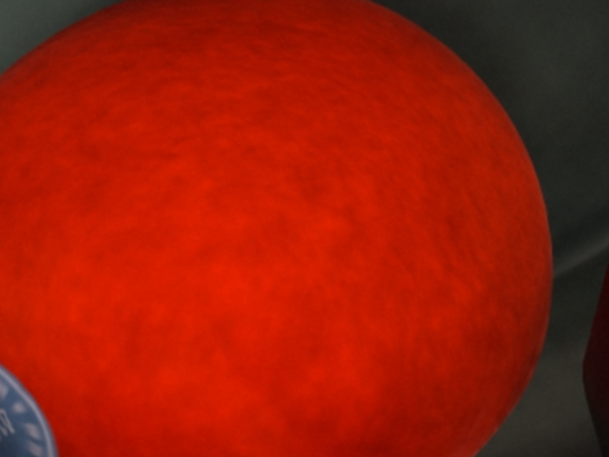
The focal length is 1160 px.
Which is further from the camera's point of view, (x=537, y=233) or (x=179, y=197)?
(x=537, y=233)

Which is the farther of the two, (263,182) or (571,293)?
(571,293)

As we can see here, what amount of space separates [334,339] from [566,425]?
0.328ft

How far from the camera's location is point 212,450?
10.5cm

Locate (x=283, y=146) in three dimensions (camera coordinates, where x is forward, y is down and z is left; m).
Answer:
(0.108, -0.008, 0.002)

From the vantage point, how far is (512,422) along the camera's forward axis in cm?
19.7

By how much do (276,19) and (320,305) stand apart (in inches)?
1.30

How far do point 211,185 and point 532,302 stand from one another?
1.73 inches

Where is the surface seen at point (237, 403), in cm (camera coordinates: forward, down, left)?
(10.3, 1.6, 0.6)

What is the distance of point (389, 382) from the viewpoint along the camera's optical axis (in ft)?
0.35

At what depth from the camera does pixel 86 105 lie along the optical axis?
0.11 m

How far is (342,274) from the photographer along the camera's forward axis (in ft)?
0.34

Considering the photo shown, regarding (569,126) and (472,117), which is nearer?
(472,117)

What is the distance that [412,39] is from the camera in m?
0.13

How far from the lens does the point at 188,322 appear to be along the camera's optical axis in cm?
10.2

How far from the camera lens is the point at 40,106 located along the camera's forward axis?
11.8cm

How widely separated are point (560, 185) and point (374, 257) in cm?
9.2
